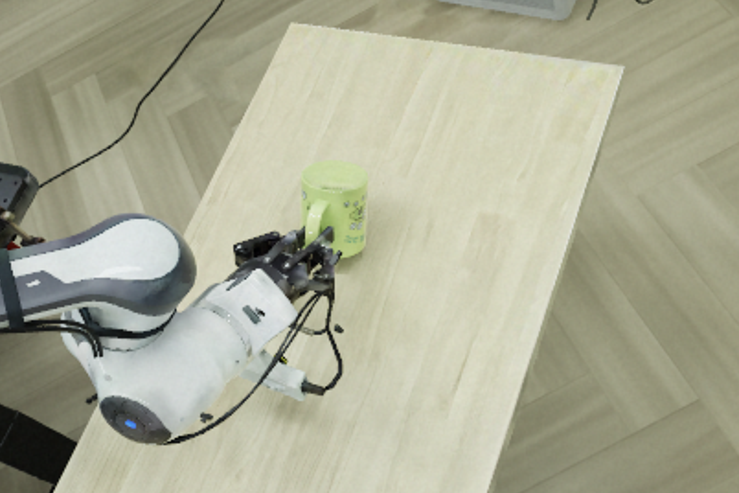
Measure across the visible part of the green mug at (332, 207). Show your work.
True span ≈ 8.3 cm
Edge pixels: (300, 206), (367, 210)
Apparent span = √((367 − 300)² + (210 − 206)²) = 67 px
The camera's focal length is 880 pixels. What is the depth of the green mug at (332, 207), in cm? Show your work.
Distance from the camera = focal length × true span / apparent span = 880 × 8.3 / 67 = 109.0 cm
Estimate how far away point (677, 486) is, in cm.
155.5
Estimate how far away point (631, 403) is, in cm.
164.3
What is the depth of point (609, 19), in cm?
207.3
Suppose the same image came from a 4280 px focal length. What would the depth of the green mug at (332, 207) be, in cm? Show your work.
Distance from the camera = focal length × true span / apparent span = 4280 × 8.3 / 67 = 530.2 cm
